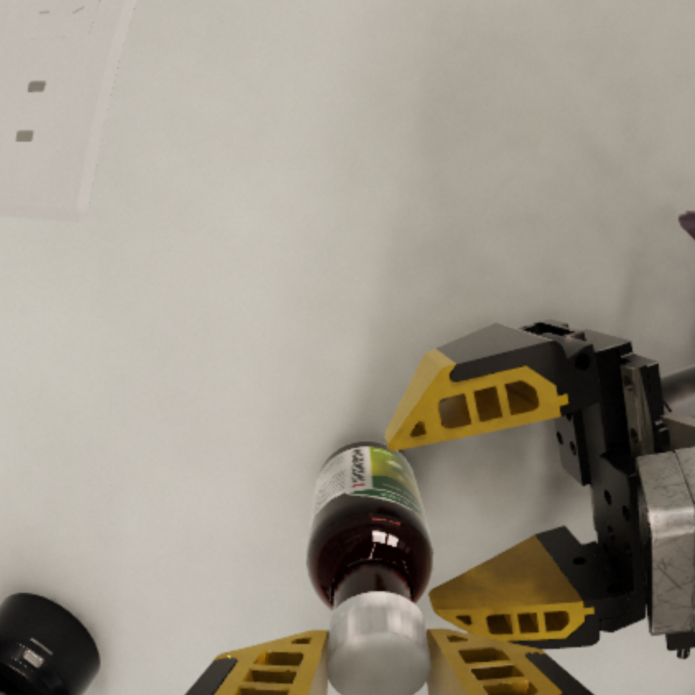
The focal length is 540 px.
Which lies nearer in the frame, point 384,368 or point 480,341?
point 480,341

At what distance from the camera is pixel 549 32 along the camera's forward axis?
225 mm

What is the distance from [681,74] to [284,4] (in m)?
0.205

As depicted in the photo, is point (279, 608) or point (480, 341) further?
point (279, 608)

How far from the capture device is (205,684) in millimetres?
96

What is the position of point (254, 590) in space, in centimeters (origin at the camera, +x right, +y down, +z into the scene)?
(-5.2, 13.3, 27.5)

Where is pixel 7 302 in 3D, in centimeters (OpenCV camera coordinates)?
(-18.0, -2.8, 24.9)

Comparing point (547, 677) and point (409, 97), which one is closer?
point (547, 677)

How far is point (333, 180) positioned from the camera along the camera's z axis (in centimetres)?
23.9

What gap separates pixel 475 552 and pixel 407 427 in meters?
0.127

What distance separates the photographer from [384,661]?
0.127 metres

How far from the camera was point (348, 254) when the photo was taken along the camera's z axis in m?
0.245

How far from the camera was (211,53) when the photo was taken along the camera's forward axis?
229 millimetres

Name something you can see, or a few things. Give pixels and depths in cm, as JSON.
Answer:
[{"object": "dark brown medicine bottle", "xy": [351, 552], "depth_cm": 17.0}, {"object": "white power strip", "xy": [43, 134], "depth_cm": 23.3}]

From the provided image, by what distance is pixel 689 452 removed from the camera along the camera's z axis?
0.431 feet

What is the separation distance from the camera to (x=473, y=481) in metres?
0.263

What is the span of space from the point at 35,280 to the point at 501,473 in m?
0.259

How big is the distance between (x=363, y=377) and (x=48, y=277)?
0.168m
